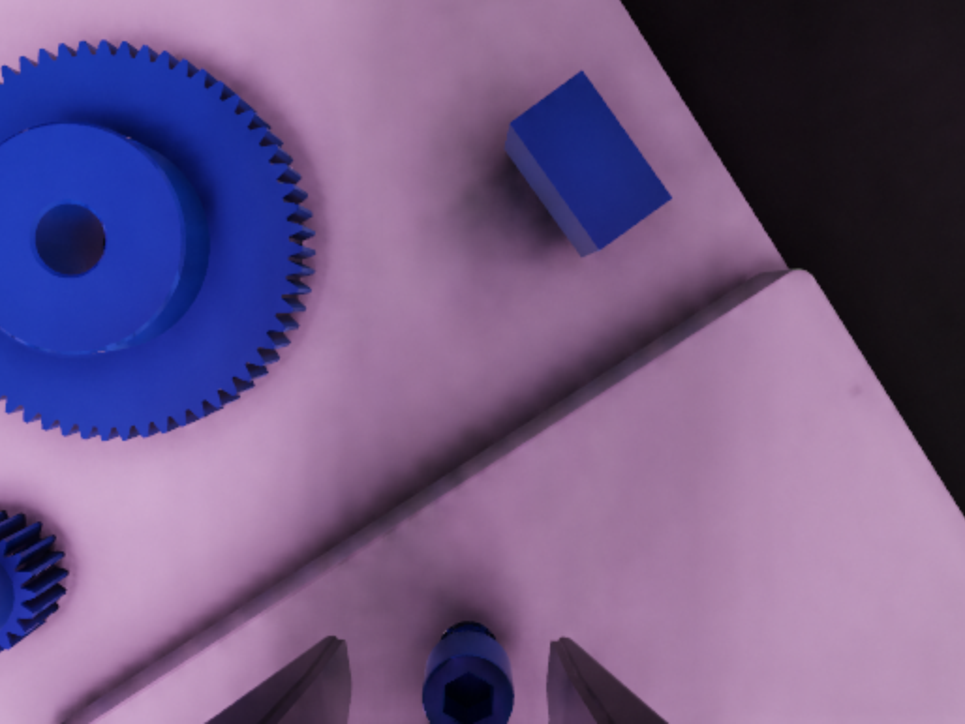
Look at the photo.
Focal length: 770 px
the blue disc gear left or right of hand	Left.
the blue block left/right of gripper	Right.
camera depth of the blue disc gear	11 cm.
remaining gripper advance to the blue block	3 cm.
